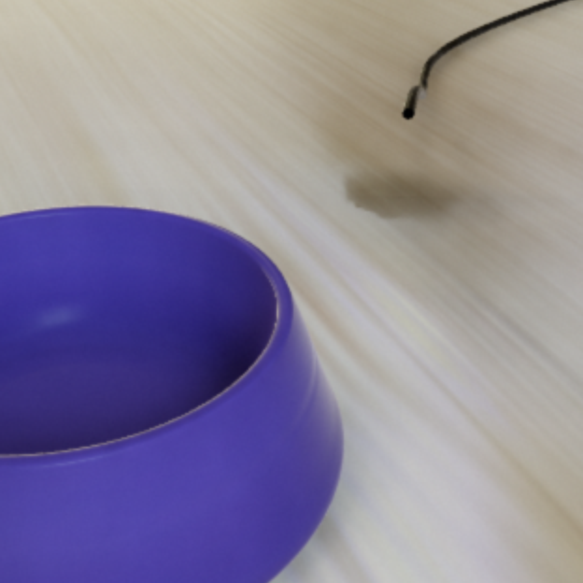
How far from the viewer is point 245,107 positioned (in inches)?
15.89

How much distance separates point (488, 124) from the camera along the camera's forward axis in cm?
38.6

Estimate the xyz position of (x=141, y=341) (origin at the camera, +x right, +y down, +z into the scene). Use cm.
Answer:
(-3.8, 1.3, 23.6)

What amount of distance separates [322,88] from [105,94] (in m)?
0.100

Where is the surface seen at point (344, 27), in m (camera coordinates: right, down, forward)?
(0.030, -0.149, 0.519)

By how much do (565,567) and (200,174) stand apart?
0.203 metres

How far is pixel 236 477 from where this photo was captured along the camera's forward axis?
165mm

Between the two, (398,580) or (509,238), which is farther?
(509,238)

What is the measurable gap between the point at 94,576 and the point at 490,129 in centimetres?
27.7

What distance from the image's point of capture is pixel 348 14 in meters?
0.544

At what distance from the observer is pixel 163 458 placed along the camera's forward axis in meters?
0.156

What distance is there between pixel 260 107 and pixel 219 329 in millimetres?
200

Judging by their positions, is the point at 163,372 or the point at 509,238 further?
the point at 509,238

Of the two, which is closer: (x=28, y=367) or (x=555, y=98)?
(x=28, y=367)

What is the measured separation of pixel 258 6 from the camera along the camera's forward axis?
56.1 centimetres

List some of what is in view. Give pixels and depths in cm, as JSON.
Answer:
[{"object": "purple bowl", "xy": [169, 408], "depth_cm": 21.4}]

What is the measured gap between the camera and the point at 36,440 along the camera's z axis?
204 mm

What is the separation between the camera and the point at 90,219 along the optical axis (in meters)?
0.230
